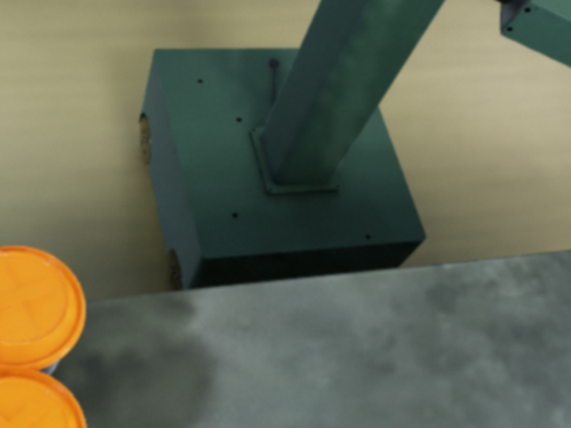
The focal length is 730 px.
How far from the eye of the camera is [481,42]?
2.696 meters

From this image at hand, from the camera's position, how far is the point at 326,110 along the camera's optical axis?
1482 mm

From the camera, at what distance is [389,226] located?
1.726 meters

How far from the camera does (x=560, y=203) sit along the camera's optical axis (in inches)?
94.62

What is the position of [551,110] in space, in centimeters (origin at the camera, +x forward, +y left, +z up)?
(261.8, -86.3, 32.3)

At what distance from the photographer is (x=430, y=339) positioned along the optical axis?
26.10 inches

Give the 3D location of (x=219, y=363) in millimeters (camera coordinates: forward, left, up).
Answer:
(585, 53, -122)

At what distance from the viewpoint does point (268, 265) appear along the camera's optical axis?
1635 millimetres

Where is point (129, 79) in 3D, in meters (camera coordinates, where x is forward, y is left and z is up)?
(2.141, 0.449, 0.379)

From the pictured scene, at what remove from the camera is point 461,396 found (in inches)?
25.24

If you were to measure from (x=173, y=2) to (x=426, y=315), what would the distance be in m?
1.897

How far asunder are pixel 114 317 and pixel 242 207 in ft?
3.459

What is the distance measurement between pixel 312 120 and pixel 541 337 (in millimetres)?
870

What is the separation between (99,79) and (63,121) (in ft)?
0.618

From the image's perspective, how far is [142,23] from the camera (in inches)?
89.34

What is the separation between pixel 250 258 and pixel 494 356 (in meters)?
0.946

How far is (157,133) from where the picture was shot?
1.815 metres

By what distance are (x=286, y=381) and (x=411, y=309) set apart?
0.145 meters
